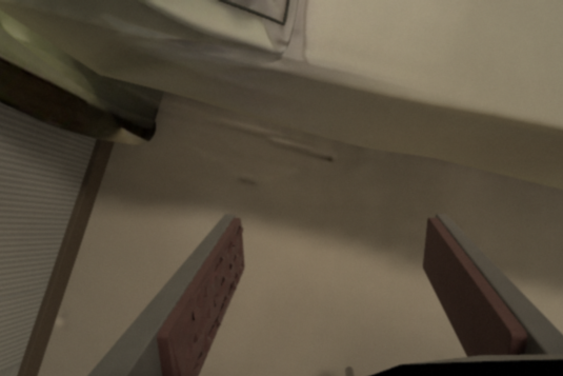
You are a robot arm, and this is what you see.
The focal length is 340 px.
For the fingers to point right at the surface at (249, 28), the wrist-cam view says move up.
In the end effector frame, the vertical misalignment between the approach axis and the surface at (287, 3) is 13.6 cm up.
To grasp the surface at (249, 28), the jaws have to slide left.
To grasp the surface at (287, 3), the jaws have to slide left.
